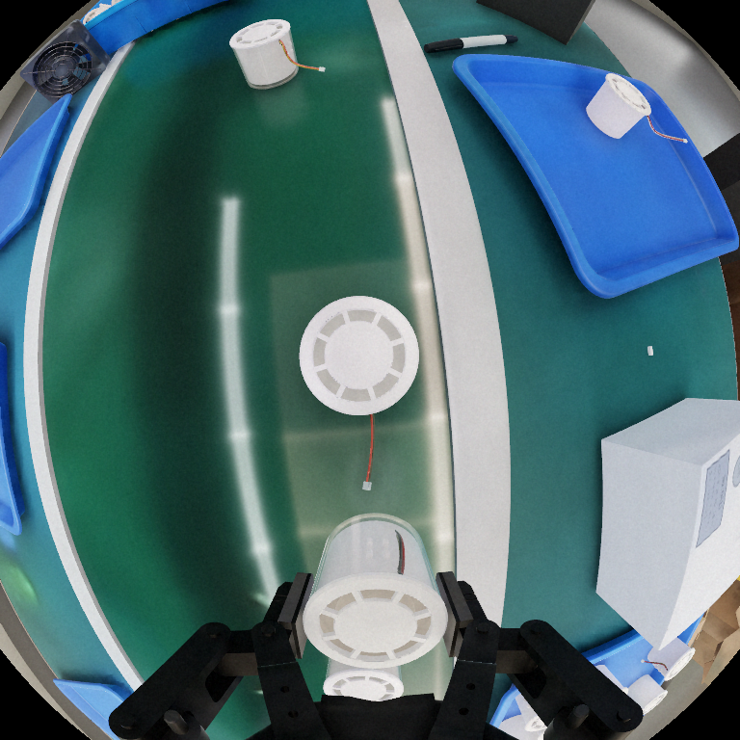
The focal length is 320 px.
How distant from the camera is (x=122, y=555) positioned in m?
0.205

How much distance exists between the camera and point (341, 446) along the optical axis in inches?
8.16

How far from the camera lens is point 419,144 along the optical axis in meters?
0.205

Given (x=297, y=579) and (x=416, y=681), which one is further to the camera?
(x=416, y=681)

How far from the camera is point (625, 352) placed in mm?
201

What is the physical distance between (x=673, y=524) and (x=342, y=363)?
0.222 m

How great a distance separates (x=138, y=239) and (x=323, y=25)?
0.335m

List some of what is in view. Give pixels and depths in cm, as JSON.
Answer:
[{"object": "blue tray", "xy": [621, 196], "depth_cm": 20.0}, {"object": "white air machine box", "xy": [666, 536], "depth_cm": 11.8}, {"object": "white cylindrical component", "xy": [352, 627], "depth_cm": 9.5}]

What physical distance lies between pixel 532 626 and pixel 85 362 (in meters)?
0.356

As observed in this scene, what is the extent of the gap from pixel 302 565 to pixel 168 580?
140 mm

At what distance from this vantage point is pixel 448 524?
205 millimetres

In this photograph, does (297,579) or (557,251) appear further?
(557,251)

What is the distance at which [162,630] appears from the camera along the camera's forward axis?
0.203 m

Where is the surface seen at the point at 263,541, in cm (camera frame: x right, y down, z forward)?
(-7.9, 12.8, 20.6)

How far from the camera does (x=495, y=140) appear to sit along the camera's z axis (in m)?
0.206

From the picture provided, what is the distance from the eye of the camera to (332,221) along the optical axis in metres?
0.211

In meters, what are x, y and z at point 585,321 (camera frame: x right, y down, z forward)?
(0.163, -0.037, 0.201)
